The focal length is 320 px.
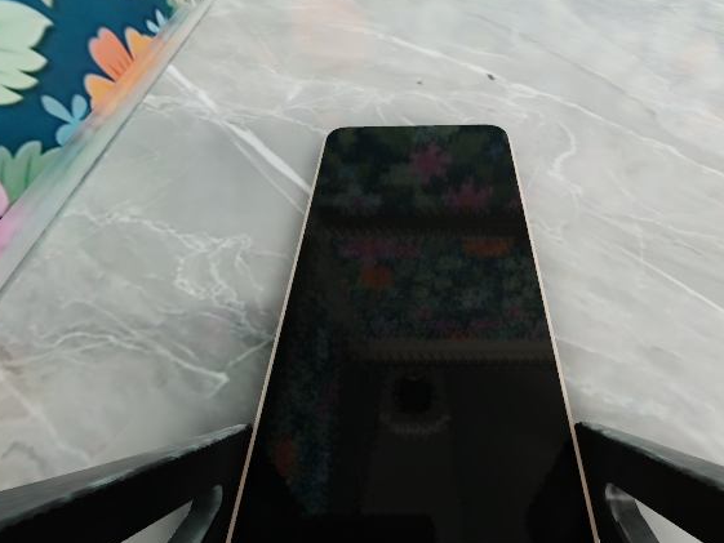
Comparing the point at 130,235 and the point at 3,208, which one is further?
the point at 3,208

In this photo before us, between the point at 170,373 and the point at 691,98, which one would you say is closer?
the point at 170,373

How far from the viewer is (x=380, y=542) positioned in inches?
2.47

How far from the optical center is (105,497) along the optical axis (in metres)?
0.047

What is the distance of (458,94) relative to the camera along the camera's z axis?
0.550ft

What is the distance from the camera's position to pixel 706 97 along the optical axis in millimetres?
143

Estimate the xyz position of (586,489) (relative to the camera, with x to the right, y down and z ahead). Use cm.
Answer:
(5.0, 4.8, 6.0)

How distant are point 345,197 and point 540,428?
92mm

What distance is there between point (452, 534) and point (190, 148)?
0.592 ft

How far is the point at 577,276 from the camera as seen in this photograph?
0.103 metres

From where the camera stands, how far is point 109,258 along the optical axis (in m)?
0.138

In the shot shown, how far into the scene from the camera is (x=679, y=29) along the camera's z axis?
0.588 feet

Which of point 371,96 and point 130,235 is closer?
point 130,235

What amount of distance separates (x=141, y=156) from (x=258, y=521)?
163 mm

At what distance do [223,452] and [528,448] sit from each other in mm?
66

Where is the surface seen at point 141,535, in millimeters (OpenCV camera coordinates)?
(-52, 65, 88)

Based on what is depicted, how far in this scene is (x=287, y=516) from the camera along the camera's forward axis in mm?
69
